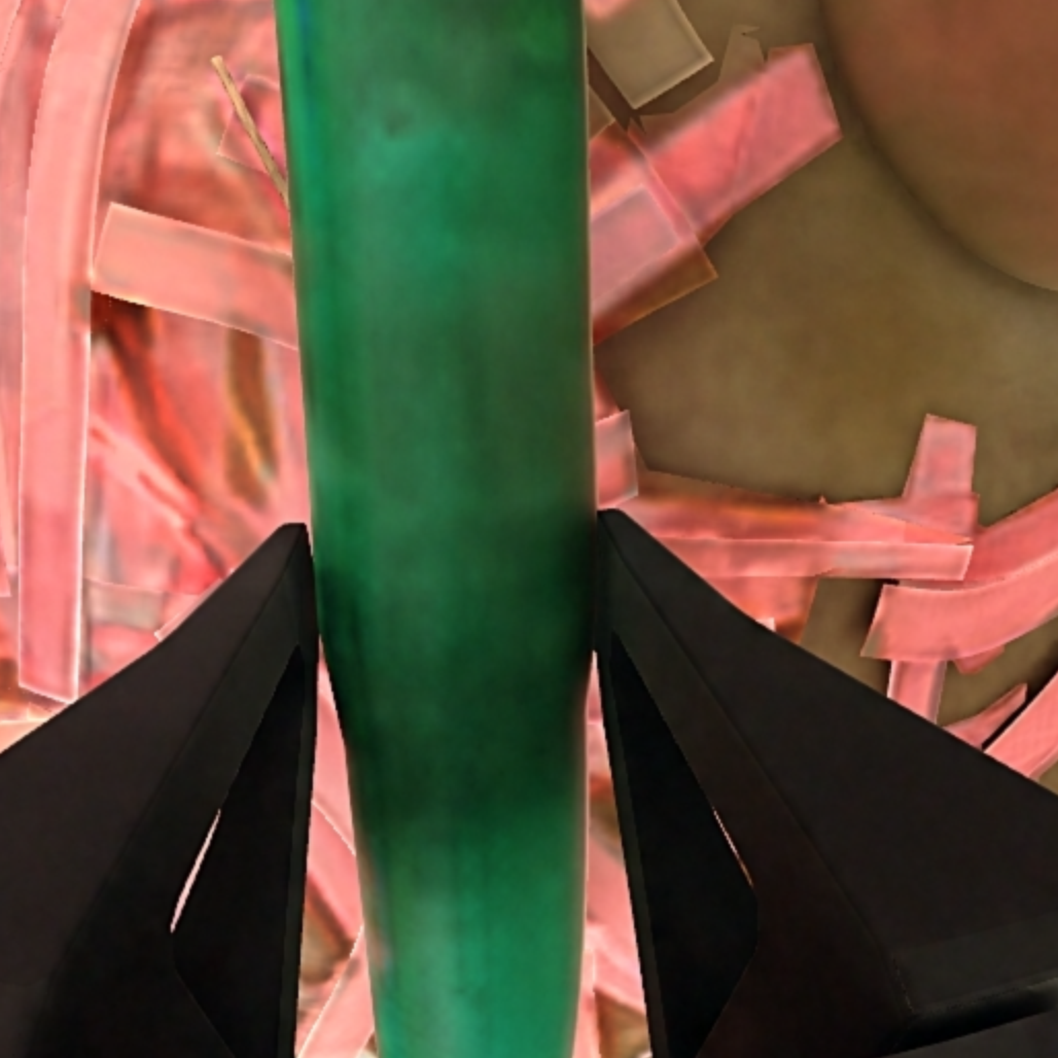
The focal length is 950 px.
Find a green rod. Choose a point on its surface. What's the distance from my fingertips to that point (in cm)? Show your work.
Where the fingertips would meet: pixel (452, 556), depth ≈ 11.3 cm
Green rod: pixel (490, 737), depth ≈ 10.2 cm
Forward = object depth − fingertip depth = 10.2 − 11.3 = -1.1 cm
Right of the fingertips ≈ 0.4 cm
Down from the fingertips ≈ 1.9 cm
Straight-line distance = √(forward² + right² + down²) = √((-1.1)² + 0.4² + 1.9²) = 2.2 cm
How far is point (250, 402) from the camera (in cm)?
16.1
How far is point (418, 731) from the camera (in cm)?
10.0
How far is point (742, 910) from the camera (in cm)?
8.4
